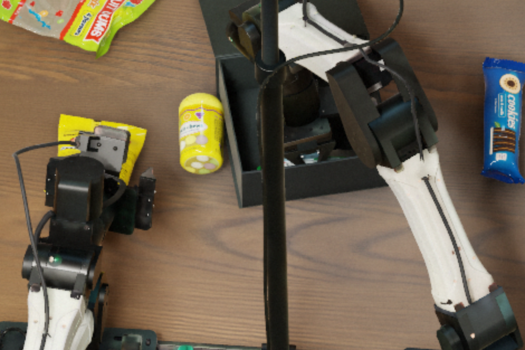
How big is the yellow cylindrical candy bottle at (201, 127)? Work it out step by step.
Actual span ≈ 10.5 cm
Opposite edges: (201, 92), (201, 174)
Apparent span = 174 − 92 = 82 px
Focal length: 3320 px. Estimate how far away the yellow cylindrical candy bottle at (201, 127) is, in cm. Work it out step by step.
Depth = focal length × actual span ÷ apparent span = 3320 × 10.5 ÷ 82 = 425.1 cm
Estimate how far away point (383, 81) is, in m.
3.89
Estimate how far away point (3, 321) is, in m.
4.09
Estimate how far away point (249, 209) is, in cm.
420.7
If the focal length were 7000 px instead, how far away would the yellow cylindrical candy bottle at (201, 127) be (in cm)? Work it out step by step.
Depth = focal length × actual span ÷ apparent span = 7000 × 10.5 ÷ 82 = 896.3 cm
